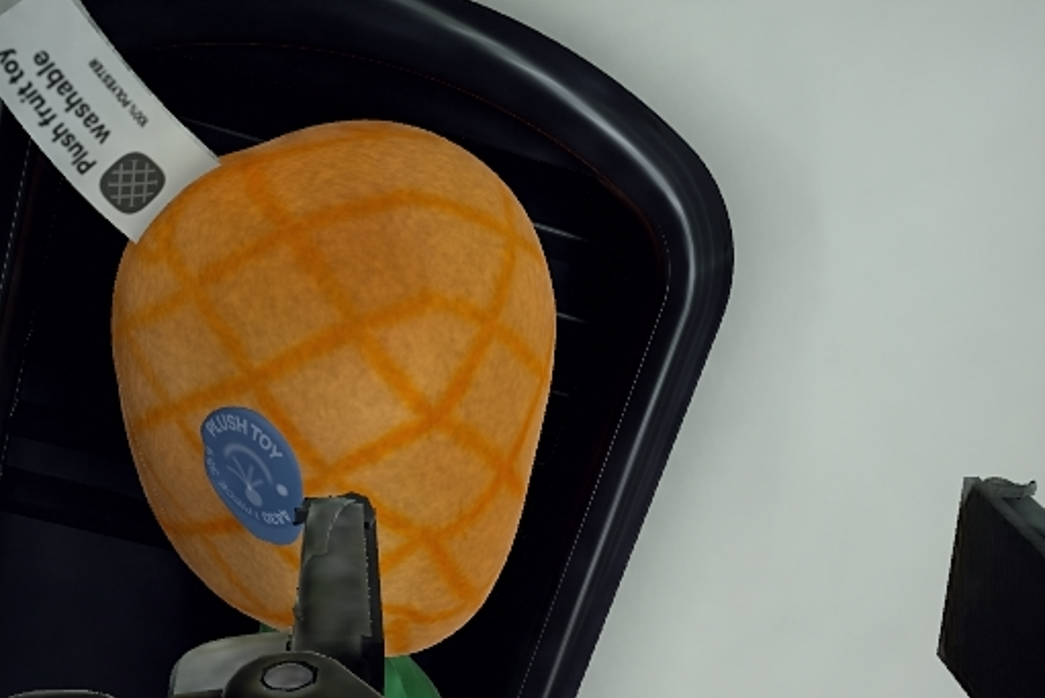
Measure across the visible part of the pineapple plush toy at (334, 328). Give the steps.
Physical size ≈ 8.0 cm
Opposite edges: (122, 413), (541, 247)
Size in the image = √((541 − 122)² + (413 − 247)²) = 451 px
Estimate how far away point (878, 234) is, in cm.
31.6
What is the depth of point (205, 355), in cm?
24.0
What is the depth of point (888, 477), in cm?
33.8
